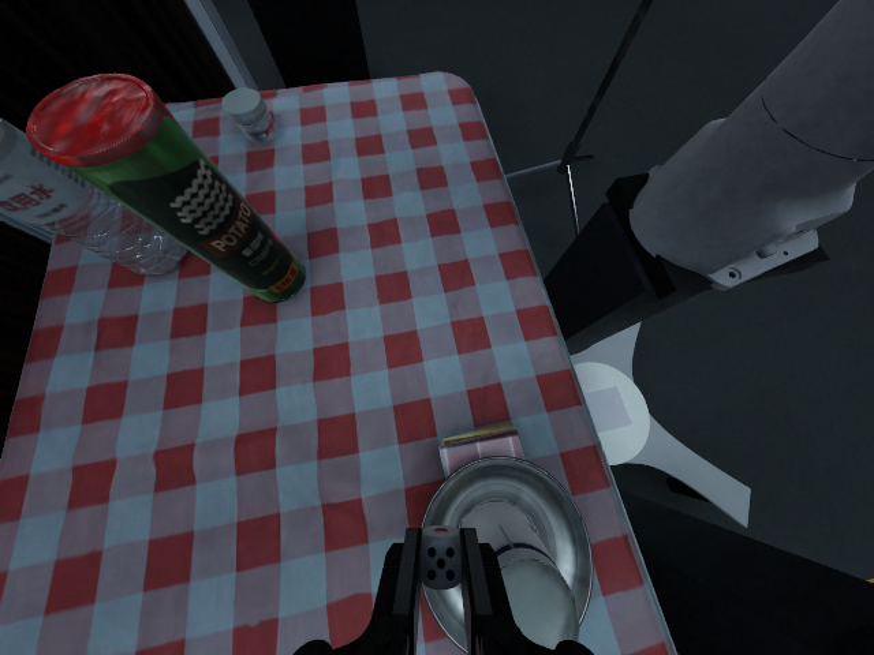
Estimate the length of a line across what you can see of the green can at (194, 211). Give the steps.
Physical span ≈ 6.6 cm
Endpoints: (175, 241), (221, 173)
Span in the image = √((221 − 175)² + (241 − 173)²) = 82 px
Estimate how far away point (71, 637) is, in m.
0.239
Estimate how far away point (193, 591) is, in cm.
24.9
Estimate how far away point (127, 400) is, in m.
0.301
